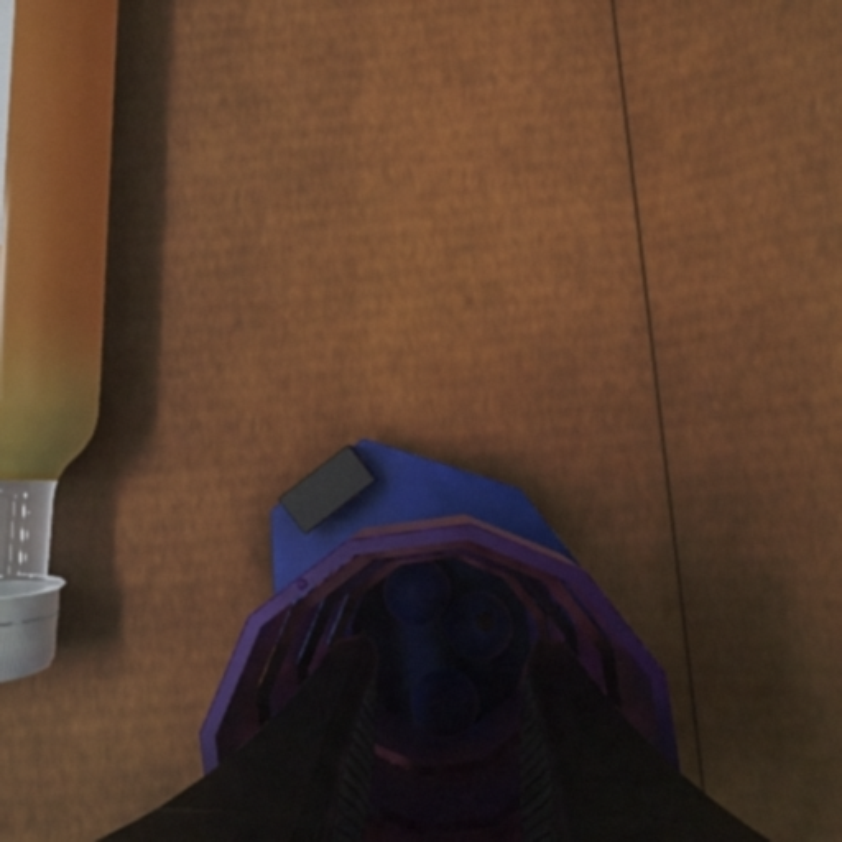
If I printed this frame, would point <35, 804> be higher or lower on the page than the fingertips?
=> Lower.
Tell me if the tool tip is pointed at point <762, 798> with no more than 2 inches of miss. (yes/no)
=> No.
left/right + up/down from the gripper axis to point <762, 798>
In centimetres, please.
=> Right 7.3 centimetres; down 6.2 centimetres.
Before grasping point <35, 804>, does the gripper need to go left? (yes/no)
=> Yes.
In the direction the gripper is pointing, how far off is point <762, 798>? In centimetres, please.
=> 5.2 centimetres.
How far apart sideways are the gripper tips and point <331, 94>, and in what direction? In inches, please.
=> Left 1.3 inches.
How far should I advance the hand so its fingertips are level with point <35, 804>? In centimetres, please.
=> 5.5 centimetres.
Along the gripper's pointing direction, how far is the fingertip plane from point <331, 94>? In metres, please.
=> 0.118 metres.
